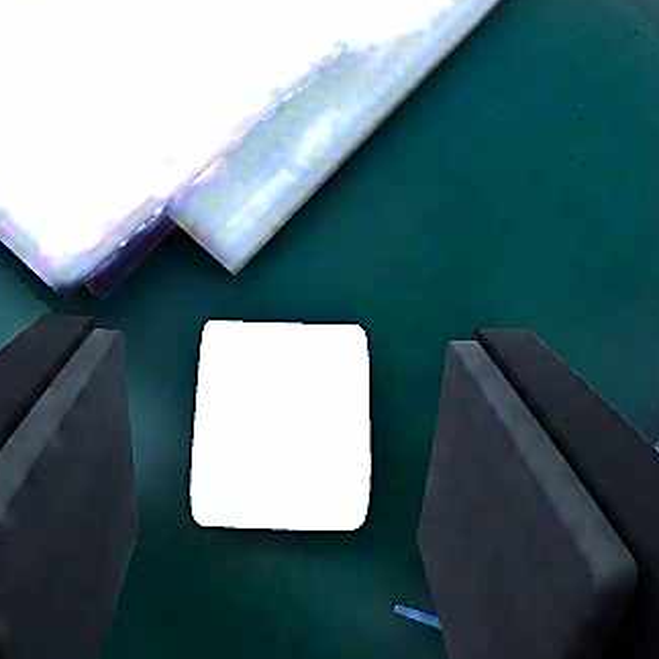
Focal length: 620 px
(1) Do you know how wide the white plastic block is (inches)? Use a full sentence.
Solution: Width-wise, the white plastic block comes in at 0.9in.
